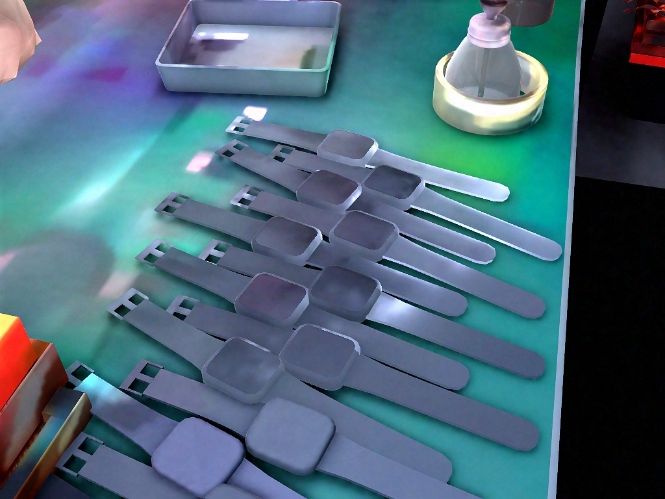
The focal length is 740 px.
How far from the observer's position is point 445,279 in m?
0.506

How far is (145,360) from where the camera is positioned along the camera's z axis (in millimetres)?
458

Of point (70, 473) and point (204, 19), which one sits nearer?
point (70, 473)

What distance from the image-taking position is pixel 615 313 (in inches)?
42.40

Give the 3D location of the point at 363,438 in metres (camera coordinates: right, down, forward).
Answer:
(0.018, 0.106, 0.417)

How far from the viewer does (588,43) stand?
5.927 ft

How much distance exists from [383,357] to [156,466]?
5.84 inches

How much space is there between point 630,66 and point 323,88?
1.757 m

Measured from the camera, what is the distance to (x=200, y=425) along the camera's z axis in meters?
0.416

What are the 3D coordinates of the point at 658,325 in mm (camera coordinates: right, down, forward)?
(464, 109, 1059)

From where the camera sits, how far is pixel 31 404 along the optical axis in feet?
1.321

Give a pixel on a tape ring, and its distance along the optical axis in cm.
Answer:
(447, 105), 63.8 cm

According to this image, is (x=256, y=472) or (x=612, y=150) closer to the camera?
(x=256, y=472)

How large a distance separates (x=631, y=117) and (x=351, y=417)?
1772mm

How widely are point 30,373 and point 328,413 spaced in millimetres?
164

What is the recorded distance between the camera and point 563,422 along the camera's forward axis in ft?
3.100

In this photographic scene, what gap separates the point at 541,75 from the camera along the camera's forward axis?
643 millimetres

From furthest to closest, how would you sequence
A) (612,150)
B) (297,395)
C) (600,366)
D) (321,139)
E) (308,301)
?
1. (612,150)
2. (600,366)
3. (321,139)
4. (308,301)
5. (297,395)
